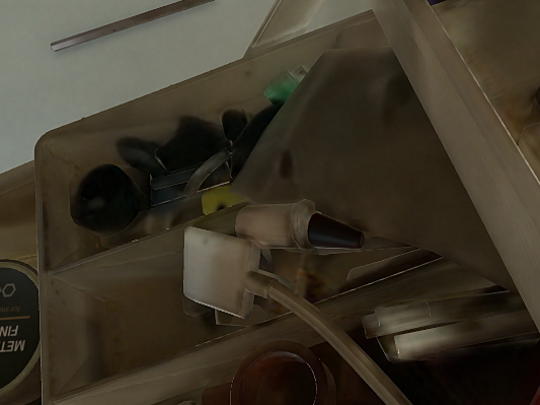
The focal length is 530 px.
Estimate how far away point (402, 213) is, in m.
0.14
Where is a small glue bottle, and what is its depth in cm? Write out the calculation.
Pixel: (300, 229)
Opposite edges: (236, 224), (346, 224)
Size in pixels = 346 - 236 = 110 px
Actual size ≈ 3.1 cm
Distance = focal length · actual size / size in pixels = 530 · 3.1 / 110 = 14.9 cm
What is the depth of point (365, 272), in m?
0.16
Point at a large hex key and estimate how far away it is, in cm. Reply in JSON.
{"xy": [174, 8], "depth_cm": 39.5}
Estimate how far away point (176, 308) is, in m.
0.18
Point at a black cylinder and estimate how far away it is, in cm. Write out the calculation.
Pixel: (105, 195)
Opposite edges: (77, 175), (127, 225)
Size in pixels = √((127 - 77)² + (225 - 175)²) = 71 px
Actual size ≈ 2.6 cm
Distance = focal length · actual size / size in pixels = 530 · 2.6 / 71 = 19.4 cm
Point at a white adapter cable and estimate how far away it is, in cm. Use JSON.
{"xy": [222, 269], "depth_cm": 14.4}
